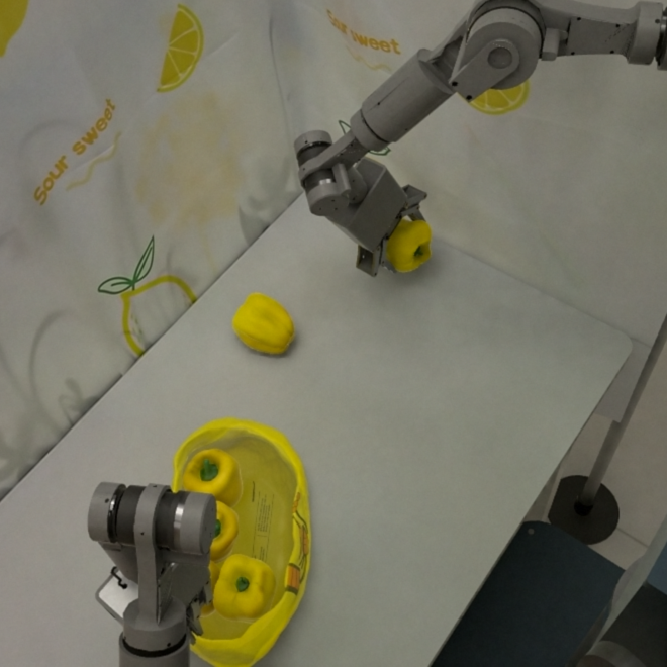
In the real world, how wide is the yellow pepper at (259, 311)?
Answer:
approximately 93 mm
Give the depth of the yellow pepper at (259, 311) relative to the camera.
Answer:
approximately 1192 mm
